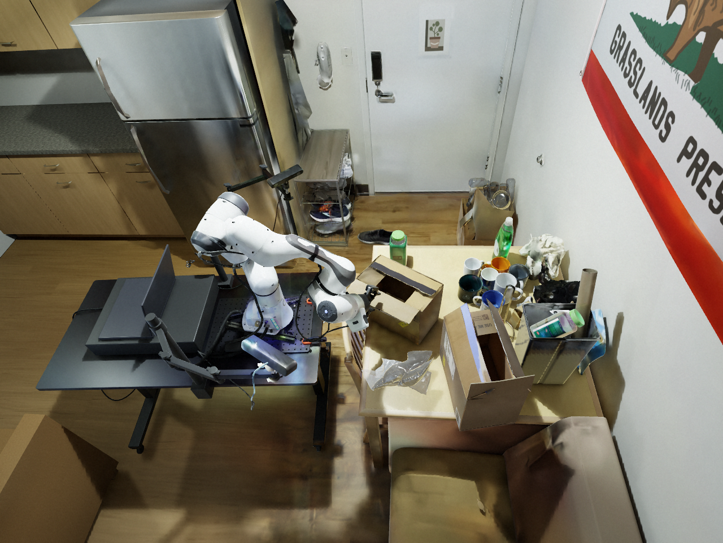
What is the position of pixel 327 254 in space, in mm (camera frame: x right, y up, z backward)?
(-107, 53, -1373)

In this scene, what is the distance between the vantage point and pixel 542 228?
238.0 cm

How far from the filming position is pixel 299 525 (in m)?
2.111

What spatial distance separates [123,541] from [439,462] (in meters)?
1.622

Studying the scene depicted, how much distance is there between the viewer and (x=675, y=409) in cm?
117.7

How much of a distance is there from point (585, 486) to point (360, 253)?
7.205ft

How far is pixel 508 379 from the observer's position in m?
1.307

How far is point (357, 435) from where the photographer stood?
7.804 ft

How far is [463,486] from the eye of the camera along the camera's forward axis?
5.693 ft

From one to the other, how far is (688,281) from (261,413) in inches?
84.51

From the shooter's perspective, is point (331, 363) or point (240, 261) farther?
point (331, 363)

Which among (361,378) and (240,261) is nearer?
(240,261)

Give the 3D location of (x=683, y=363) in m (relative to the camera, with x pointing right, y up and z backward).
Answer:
(0.856, -0.246, -1.148)

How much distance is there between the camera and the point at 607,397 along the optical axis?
1.580 meters

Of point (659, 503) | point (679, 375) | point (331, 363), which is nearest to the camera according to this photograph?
point (679, 375)

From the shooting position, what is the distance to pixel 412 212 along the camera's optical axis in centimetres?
353.3

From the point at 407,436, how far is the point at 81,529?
1.637m

